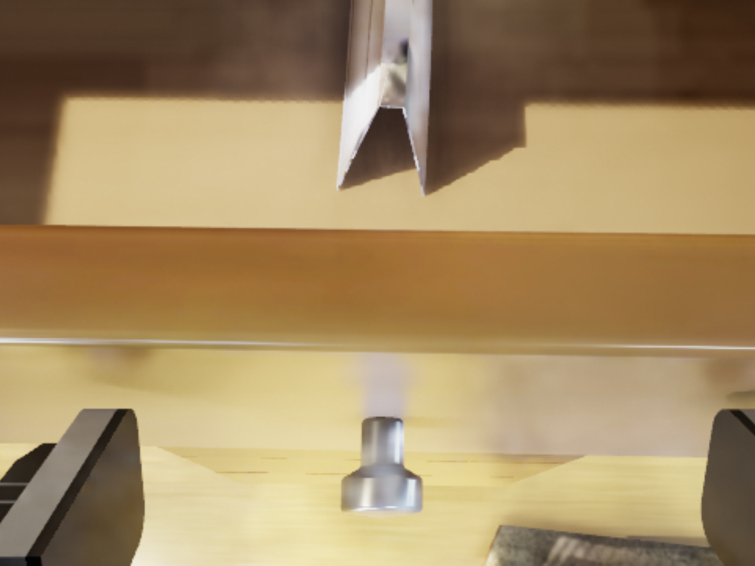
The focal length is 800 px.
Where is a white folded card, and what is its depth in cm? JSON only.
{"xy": [386, 27], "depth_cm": 18.8}
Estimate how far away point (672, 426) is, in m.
0.151
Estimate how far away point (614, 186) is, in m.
0.219
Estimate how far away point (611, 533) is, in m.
1.125
